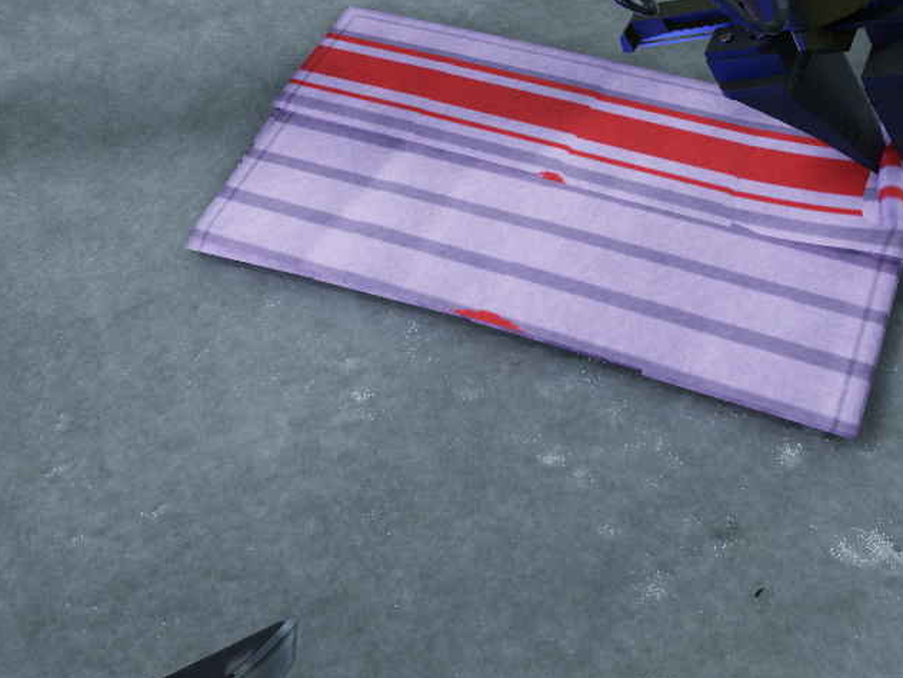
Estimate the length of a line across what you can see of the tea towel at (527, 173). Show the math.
Actual size ≈ 28.7 cm
Endpoints: (274, 101), (898, 280)
Apparent size = √((898 - 274)² + (280 - 101)²) = 649 px
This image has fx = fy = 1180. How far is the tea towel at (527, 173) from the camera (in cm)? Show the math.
Depth = focal length × actual size / apparent size = 1180 × 28.7 / 649 = 52.2 cm
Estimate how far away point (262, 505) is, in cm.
43.6
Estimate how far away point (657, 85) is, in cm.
54.3
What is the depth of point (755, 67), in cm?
43.6
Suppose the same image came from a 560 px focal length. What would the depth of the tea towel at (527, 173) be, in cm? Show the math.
Depth = focal length × actual size / apparent size = 560 × 28.7 / 649 = 24.8 cm
